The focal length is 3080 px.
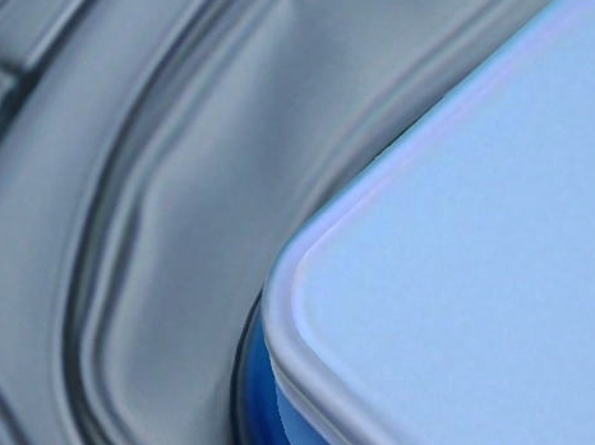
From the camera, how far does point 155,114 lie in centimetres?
58.3

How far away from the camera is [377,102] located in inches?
23.03

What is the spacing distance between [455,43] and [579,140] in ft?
0.268

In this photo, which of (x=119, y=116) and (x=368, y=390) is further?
(x=119, y=116)

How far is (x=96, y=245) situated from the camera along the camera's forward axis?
0.574 meters

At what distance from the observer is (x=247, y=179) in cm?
57.8

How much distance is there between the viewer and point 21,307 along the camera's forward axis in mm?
573

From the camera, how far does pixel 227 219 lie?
0.574 m

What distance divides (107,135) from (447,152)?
9.3 cm

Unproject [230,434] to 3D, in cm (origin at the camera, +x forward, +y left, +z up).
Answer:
(55.7, 1.2, -3.8)

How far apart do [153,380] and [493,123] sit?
8.8 centimetres

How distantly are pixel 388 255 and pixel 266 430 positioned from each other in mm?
42

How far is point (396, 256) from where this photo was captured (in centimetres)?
50.6

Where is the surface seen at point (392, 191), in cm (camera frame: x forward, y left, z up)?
(51.1, -1.6, 0.5)

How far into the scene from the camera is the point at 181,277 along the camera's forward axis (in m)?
0.570

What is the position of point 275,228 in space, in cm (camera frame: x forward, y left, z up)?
(57.3, 0.4, -0.1)

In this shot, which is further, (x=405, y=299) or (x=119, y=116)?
(x=119, y=116)

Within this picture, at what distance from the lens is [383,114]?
23.01 inches

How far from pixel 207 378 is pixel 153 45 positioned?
6.9 centimetres

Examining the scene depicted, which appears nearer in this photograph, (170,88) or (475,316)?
(475,316)
